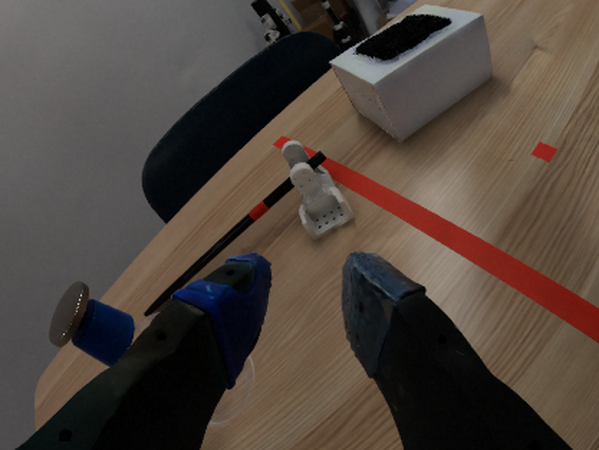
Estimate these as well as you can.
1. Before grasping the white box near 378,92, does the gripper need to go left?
Nope
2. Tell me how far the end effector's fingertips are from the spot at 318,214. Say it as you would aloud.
Nine inches
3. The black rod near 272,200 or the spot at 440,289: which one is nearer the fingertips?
The spot at 440,289
